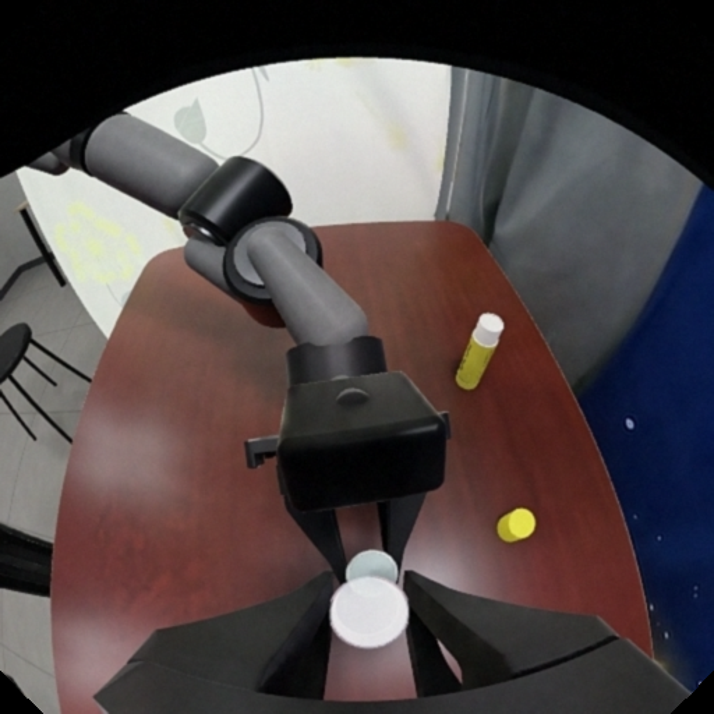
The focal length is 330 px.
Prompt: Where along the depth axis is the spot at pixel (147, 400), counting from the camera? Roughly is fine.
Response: 0.32 metres

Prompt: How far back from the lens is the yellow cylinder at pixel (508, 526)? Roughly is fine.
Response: 0.22 metres

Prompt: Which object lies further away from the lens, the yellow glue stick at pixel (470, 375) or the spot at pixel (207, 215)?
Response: the yellow glue stick at pixel (470, 375)

